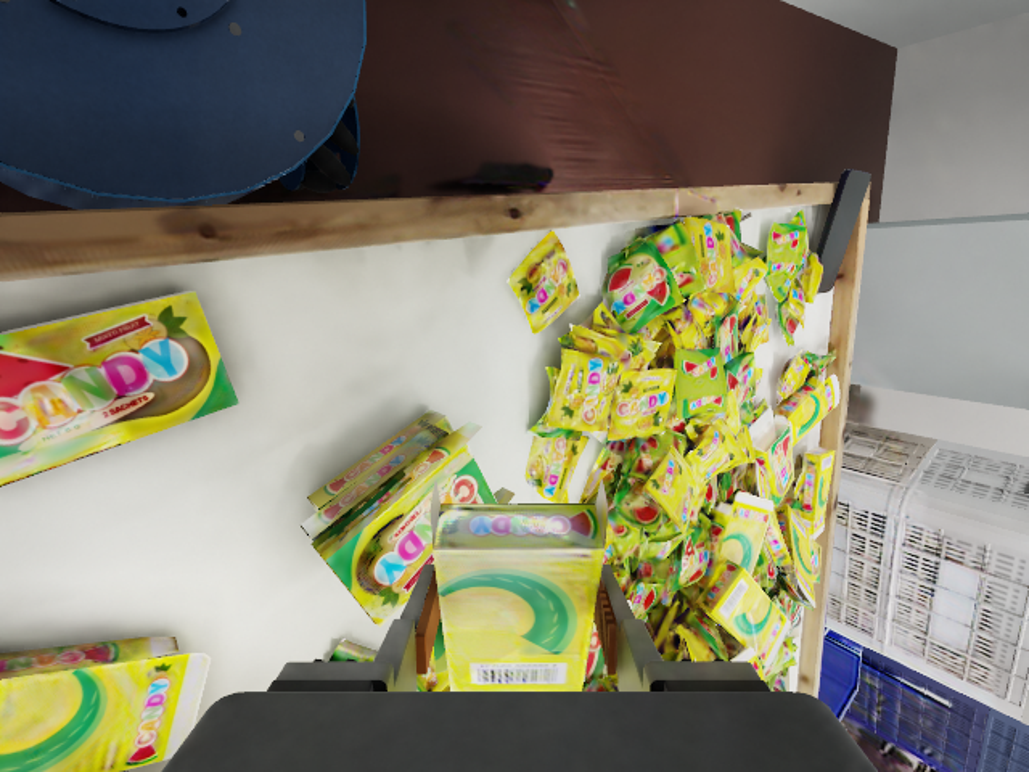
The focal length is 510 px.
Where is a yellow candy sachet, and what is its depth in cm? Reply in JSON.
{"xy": [552, 455], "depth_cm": 41.3}
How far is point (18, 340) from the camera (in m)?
0.195
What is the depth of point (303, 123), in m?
0.613
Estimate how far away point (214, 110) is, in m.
0.556
